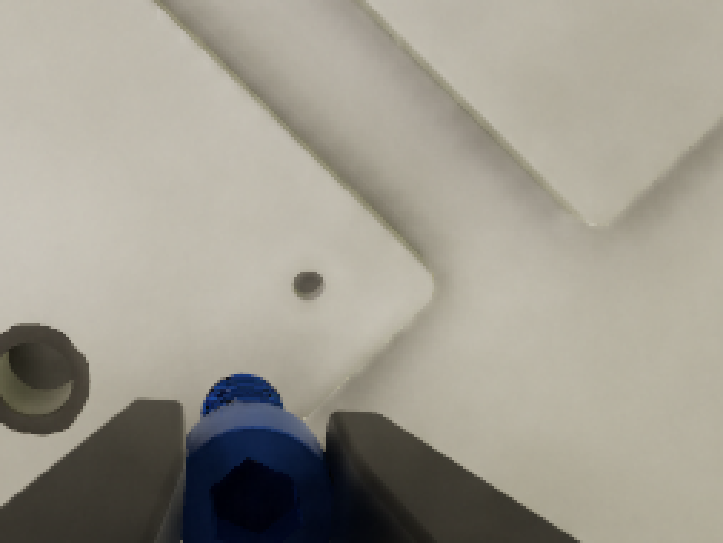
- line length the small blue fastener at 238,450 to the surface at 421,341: 0.054 metres
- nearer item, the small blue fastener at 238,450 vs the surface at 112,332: the small blue fastener at 238,450
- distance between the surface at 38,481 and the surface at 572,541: 0.033 metres
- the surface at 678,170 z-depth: 0.150 metres
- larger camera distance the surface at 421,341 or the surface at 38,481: the surface at 421,341
